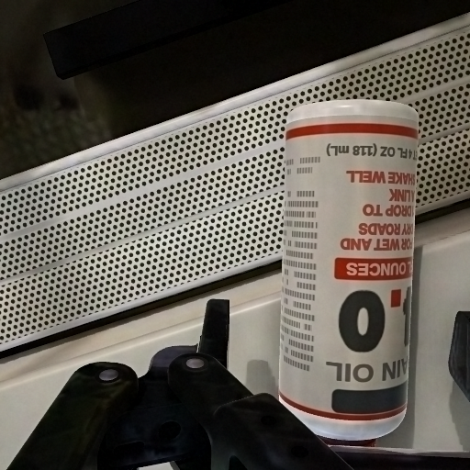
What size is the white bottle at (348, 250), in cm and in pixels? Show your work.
True size: about 10.1 cm
Edges: (343, 442), (353, 99)
Apparent size = sqrt((353 - 343)^2 + (442 - 99)^2) = 343 px
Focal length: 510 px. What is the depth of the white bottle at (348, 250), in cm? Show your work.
Distance = focal length * true size / apparent size = 510 * 10.1 / 343 = 15.0 cm
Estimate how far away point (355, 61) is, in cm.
34.6
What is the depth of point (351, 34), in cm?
94.6
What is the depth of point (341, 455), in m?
0.093
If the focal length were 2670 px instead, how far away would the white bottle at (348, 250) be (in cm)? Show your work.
Distance = focal length * true size / apparent size = 2670 * 10.1 / 343 = 78.6 cm
